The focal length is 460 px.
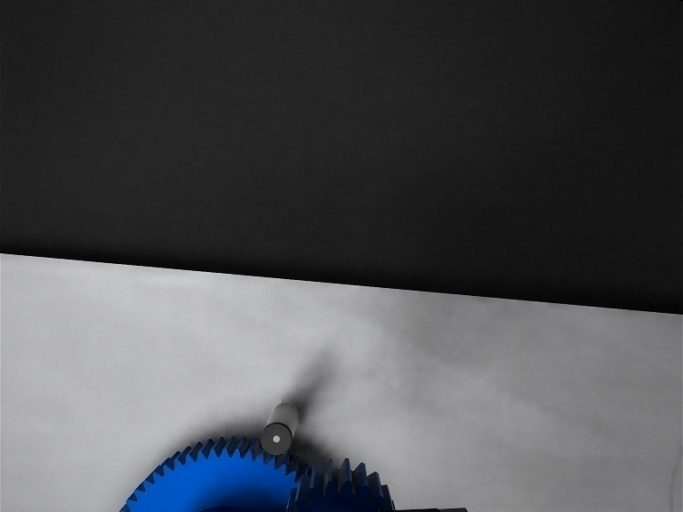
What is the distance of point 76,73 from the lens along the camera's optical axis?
0.14m

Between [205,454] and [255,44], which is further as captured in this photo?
[255,44]

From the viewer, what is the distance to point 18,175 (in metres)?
0.14

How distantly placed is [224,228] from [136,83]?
2.07 inches

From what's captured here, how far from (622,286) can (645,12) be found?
8.6cm

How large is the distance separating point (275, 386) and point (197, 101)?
89 millimetres

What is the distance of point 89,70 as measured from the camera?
141mm

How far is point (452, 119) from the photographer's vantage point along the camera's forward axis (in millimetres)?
141

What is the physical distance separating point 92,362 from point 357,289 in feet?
0.26

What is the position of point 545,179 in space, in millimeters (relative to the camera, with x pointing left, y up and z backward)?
(-62, 23, -140)

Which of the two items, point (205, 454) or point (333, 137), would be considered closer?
point (205, 454)

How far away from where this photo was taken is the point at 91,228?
139 mm

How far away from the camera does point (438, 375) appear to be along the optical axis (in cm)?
13.1

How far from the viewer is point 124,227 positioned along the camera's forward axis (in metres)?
0.14

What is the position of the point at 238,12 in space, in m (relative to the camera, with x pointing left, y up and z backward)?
(0.032, 0.076, -0.142)

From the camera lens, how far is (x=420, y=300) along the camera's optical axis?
13.2 cm

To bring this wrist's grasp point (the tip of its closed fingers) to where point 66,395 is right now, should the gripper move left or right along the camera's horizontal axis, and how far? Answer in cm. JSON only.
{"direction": "left", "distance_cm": 7.8}

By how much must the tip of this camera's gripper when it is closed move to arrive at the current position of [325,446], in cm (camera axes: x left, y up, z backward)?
(0.4, -0.1, -4.7)

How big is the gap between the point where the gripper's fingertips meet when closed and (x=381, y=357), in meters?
0.06

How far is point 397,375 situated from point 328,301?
29 mm

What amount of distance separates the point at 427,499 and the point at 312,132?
0.11 m

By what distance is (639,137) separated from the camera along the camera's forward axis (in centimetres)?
14.1

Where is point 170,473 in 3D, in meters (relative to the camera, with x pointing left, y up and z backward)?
(0.044, -0.056, -0.119)
